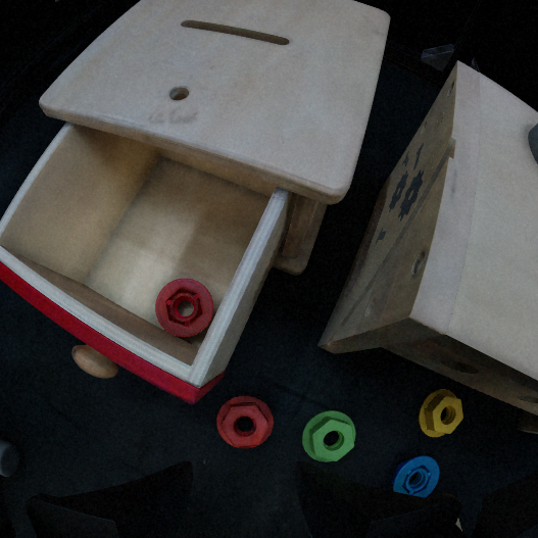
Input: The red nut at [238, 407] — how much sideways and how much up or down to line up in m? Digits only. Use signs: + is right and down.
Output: (-0.003, -0.011)
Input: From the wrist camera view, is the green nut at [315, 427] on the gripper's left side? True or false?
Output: False.
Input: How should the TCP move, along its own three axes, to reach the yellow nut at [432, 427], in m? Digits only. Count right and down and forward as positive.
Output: (+0.121, +0.015, +0.042)
